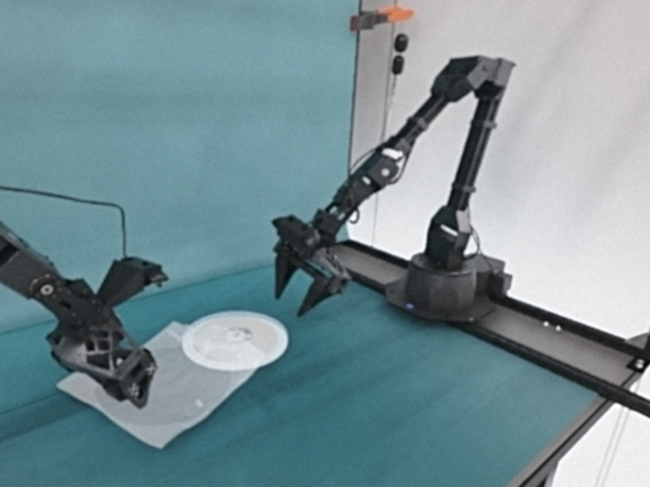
depth to point (x=620, y=427) ... 1081mm
nearer of point (x=224, y=96) and point (x=397, y=354) ... point (x=397, y=354)
point (x=336, y=361) depth (from camera) ... 737mm
larger camera distance point (x=24, y=401) or point (x=260, y=104) ... point (x=260, y=104)
point (x=142, y=191) observed depth ... 876mm
direct distance point (x=397, y=354)–point (x=620, y=427) ... 677mm
